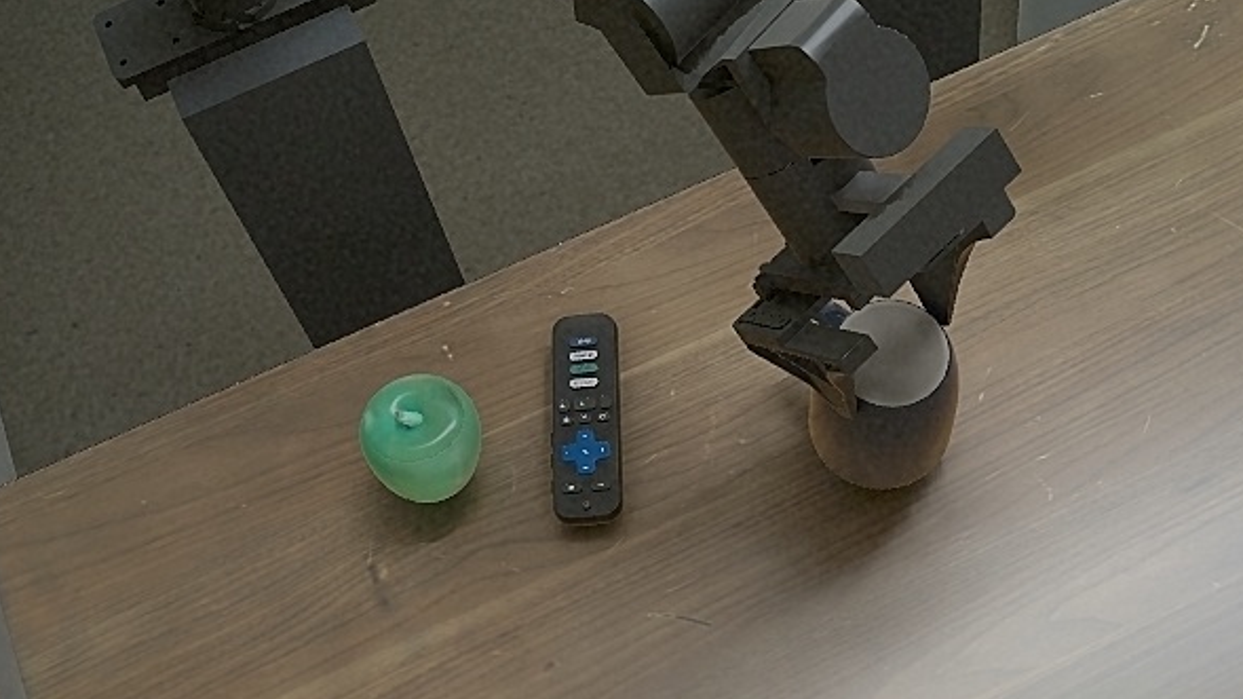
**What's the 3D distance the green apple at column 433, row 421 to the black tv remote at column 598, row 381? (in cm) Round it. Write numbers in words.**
eleven centimetres

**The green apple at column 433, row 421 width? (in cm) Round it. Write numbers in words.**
seven centimetres

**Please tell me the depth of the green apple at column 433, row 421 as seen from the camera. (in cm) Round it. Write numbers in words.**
one hundred five centimetres

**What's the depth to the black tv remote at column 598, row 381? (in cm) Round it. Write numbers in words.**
one hundred ten centimetres

